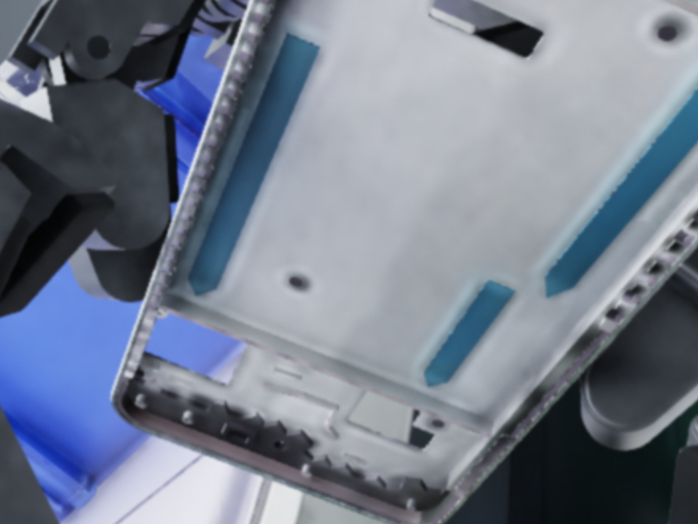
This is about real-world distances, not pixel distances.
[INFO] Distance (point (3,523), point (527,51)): 25.3 centimeters.
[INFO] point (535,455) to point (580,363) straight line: 114.8 centimeters.
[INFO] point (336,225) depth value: 20.8 centimeters.
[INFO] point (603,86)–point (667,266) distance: 3.4 centimeters.
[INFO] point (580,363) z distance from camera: 21.4 centimeters.
